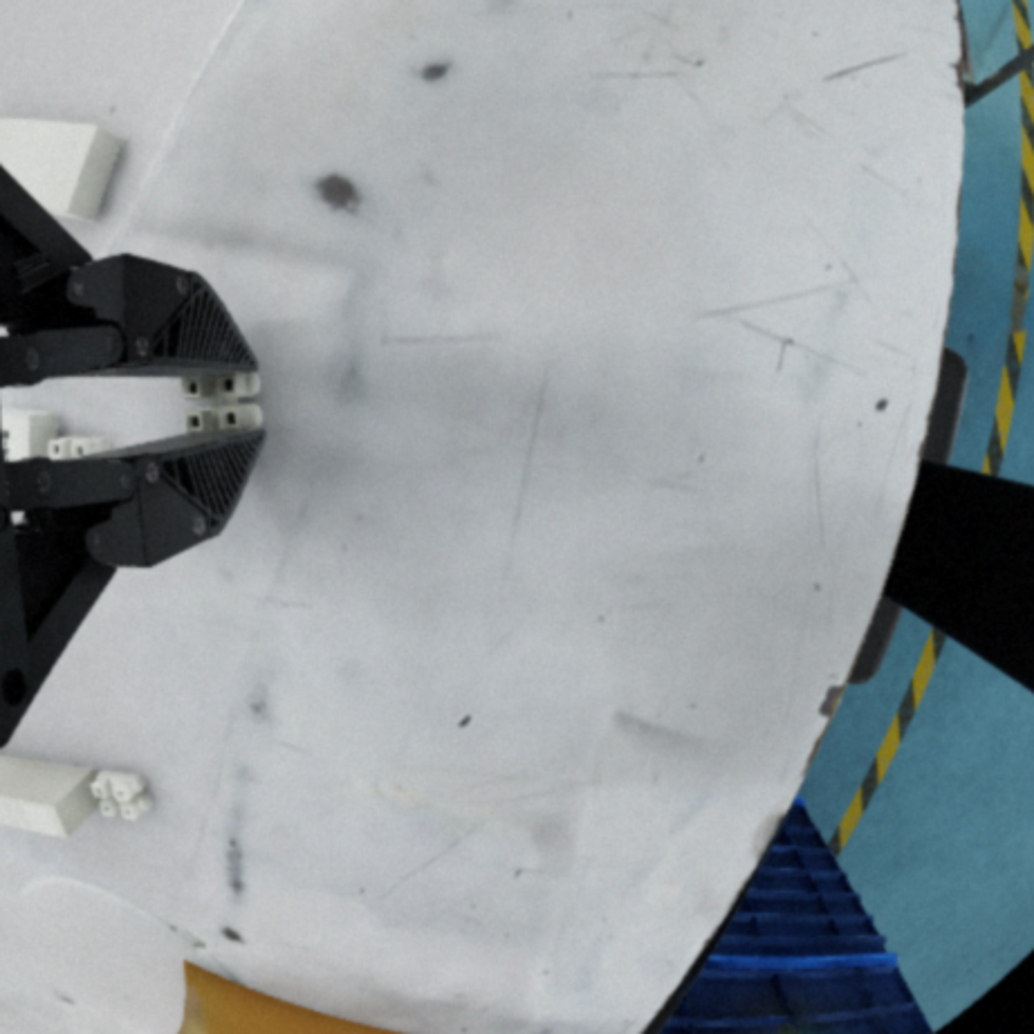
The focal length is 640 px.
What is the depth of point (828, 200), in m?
0.181
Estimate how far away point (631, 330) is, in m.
0.196
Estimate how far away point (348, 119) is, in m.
0.193
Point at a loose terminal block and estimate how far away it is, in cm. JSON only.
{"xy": [200, 422], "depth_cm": 18.5}
